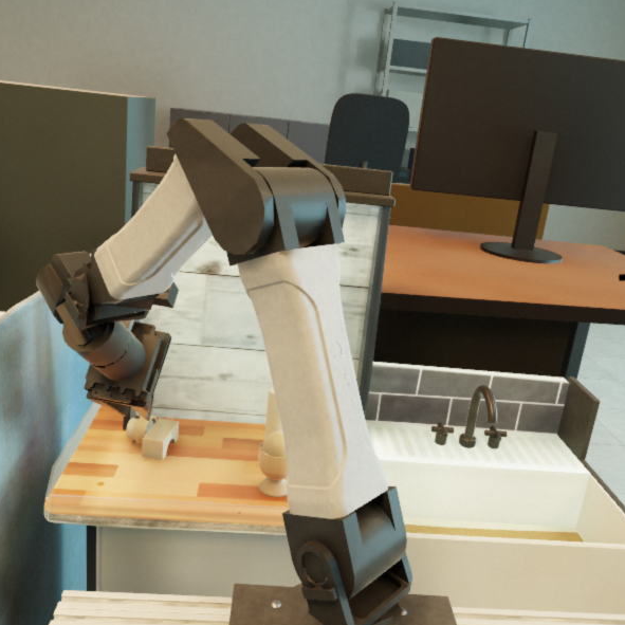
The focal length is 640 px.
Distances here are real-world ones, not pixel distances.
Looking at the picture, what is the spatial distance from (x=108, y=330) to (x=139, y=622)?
0.290 metres

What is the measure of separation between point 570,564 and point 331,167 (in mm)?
587

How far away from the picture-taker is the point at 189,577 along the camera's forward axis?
2.586ft

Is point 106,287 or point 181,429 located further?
point 181,429

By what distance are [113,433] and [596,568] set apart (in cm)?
66.0

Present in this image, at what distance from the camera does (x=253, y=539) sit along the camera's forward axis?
0.776 metres

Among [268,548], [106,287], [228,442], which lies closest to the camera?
[106,287]

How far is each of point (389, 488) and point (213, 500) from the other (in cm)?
35.3

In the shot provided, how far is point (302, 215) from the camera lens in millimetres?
467

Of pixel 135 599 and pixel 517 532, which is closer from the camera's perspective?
pixel 135 599

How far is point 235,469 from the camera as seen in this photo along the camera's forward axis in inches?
33.79

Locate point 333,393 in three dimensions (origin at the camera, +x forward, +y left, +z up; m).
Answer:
(0.468, -0.015, -0.059)

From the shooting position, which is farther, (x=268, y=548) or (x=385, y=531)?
(x=268, y=548)

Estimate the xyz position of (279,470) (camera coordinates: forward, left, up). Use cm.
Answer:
(78.8, 4.0, -19.3)

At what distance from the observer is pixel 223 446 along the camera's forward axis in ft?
2.983

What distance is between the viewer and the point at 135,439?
87.8cm

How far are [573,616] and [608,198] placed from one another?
4.136ft

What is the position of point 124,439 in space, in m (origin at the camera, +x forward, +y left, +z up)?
(0.900, 0.263, -0.177)

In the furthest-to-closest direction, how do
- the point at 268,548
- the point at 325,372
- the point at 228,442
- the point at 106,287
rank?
the point at 228,442, the point at 268,548, the point at 106,287, the point at 325,372

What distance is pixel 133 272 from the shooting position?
59.1cm

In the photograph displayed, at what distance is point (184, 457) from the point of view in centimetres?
87.2

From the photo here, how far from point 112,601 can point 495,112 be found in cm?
134.6

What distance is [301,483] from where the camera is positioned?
47.9cm
